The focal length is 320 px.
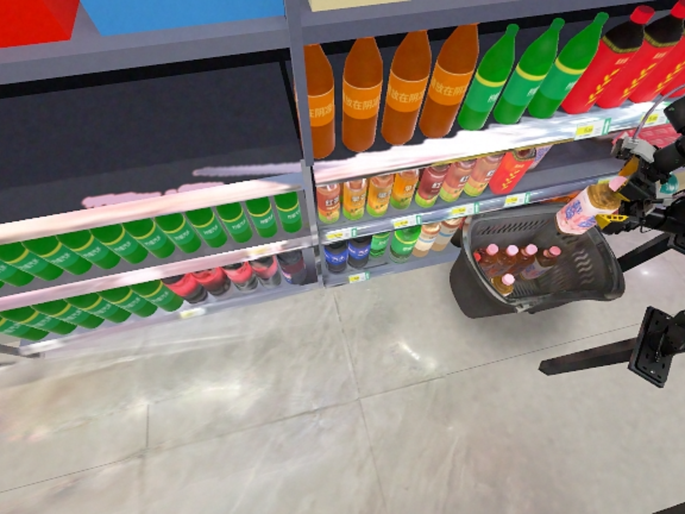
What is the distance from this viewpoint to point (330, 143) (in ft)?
2.321

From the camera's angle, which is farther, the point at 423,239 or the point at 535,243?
the point at 535,243

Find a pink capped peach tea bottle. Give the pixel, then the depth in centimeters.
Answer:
(604, 200), 83.8 centimeters

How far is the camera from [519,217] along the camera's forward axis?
1.196 m

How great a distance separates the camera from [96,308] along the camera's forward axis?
1094mm

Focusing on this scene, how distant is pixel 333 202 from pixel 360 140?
0.224 metres

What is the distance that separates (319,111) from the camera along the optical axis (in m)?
0.619

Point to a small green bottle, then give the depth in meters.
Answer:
[202, 226], 0.846 meters

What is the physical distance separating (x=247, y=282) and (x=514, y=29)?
41.86 inches

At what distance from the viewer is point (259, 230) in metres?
0.934

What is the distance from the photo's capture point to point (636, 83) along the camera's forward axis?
0.774 meters

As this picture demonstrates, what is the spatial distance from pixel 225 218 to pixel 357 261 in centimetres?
58.7

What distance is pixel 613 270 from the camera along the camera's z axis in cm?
108.4

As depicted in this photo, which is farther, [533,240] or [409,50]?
[533,240]

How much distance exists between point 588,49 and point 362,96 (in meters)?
0.492

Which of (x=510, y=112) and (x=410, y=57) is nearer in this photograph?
(x=410, y=57)

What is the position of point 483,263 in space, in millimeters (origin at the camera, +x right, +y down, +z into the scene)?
(575, 24, 1285)

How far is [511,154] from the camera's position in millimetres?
939

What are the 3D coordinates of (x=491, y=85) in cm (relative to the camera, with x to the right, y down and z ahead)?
(32.0, -36.9, 67.4)
